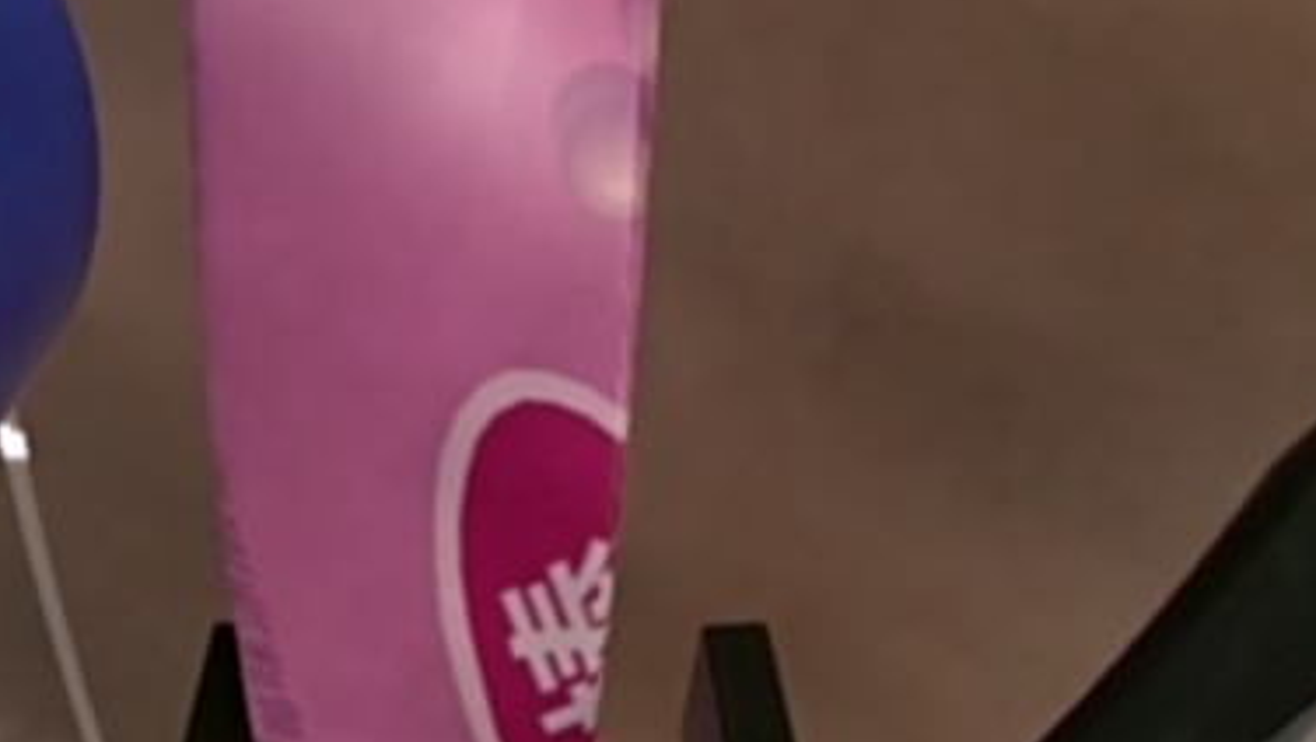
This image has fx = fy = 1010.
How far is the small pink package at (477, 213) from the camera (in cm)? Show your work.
True span ~ 3.0 cm
Edges: (193, 202), (643, 220)
Span in the image = sqrt((643 - 193)**2 + (220 - 202)**2) = 450 px
Depth = focal length * true span / span in the image = 1010 * 3.0 / 450 = 6.7 cm
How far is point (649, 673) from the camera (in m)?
0.24
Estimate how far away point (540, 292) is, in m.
0.07
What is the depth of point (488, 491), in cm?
7.2
